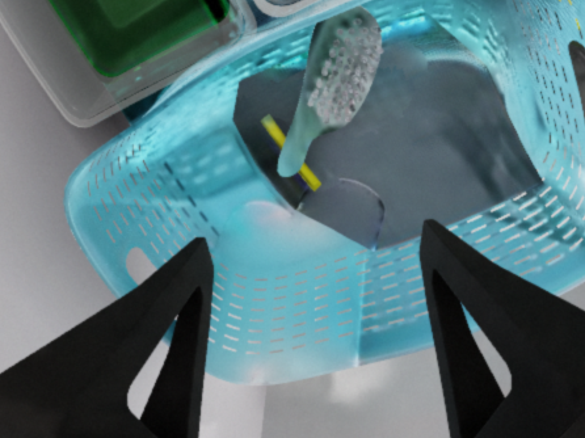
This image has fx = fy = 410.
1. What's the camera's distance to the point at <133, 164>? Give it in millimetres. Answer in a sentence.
Along the camera's viewing axis, the point at <133, 164> is 238 mm out.
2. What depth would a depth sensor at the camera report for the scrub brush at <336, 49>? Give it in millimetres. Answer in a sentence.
The depth of the scrub brush at <336, 49> is 193 mm.
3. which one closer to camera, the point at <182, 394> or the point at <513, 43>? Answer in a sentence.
In the comparison between the point at <182, 394> and the point at <513, 43>, the closer to the camera is the point at <182, 394>.
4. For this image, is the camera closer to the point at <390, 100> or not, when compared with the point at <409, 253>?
yes
